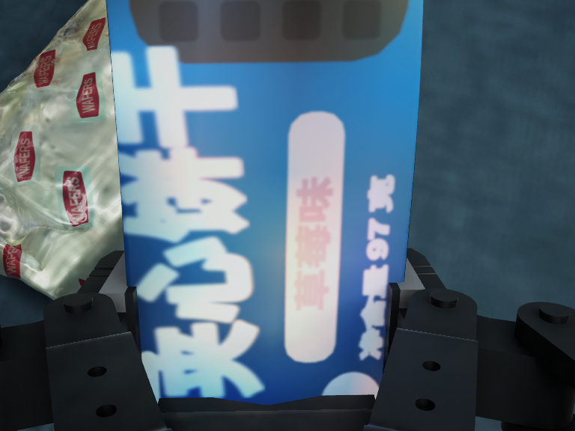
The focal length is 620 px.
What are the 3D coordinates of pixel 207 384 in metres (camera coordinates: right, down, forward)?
(-0.017, 0.035, 0.129)

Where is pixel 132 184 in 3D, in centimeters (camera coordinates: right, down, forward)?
(-2.9, -0.6, 11.4)

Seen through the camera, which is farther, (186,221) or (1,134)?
(1,134)

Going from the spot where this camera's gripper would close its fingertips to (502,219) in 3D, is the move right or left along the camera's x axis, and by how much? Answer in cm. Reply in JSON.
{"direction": "right", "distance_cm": 11.5}

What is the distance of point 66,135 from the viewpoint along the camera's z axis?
26.4 centimetres

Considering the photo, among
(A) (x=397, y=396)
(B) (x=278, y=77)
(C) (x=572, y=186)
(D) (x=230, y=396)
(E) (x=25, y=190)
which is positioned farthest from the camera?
(C) (x=572, y=186)

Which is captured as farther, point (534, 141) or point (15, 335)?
point (534, 141)

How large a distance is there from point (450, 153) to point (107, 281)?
23.9cm

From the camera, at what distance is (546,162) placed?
0.325 m

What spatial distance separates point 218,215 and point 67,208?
15.6 cm

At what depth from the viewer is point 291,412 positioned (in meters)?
0.084

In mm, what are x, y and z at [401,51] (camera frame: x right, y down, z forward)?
(20, -29, 109)

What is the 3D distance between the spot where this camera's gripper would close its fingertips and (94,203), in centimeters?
12.8

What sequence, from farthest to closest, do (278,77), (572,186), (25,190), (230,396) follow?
(572,186) > (25,190) > (230,396) > (278,77)

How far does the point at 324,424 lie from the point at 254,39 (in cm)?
6.4

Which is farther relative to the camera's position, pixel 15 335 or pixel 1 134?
pixel 1 134

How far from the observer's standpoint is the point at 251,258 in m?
0.120

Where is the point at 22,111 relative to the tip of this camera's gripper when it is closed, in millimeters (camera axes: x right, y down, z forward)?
(-109, -60, 115)

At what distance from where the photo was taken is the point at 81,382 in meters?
0.080

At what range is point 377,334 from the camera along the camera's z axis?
0.417ft

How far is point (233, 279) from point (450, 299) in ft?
0.135

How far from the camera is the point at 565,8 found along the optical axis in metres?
0.351

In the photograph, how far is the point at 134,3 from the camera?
0.104 metres

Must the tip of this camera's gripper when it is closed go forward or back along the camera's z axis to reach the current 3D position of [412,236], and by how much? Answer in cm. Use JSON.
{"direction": "forward", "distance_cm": 15.7}

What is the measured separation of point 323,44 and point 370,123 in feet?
0.054

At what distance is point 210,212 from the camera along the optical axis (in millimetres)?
116

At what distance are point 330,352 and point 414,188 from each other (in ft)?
0.665
